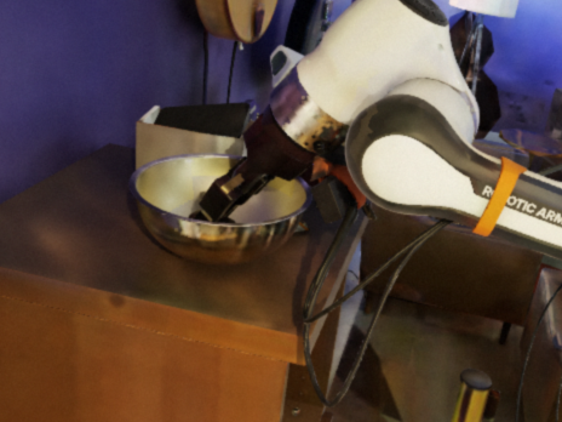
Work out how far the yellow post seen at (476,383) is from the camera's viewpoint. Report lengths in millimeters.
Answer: ~1337 mm.
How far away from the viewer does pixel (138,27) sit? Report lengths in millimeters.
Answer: ~1120 mm.
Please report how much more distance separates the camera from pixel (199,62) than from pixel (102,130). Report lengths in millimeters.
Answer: ~302 mm.
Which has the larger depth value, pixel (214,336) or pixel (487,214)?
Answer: Pixel (214,336).
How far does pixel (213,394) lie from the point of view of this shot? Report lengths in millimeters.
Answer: ~716 mm.
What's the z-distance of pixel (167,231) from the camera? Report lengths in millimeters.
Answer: ~714 mm.
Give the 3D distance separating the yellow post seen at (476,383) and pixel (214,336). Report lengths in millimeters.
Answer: ~826 mm.
